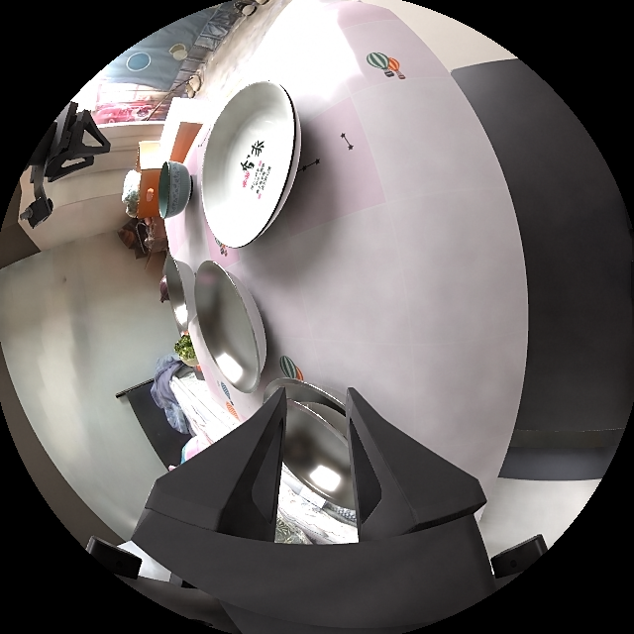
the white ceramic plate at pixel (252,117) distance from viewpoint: 16.8 cm
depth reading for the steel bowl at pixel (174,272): 42.4 cm
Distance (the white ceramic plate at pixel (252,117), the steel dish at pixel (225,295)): 24.2 cm
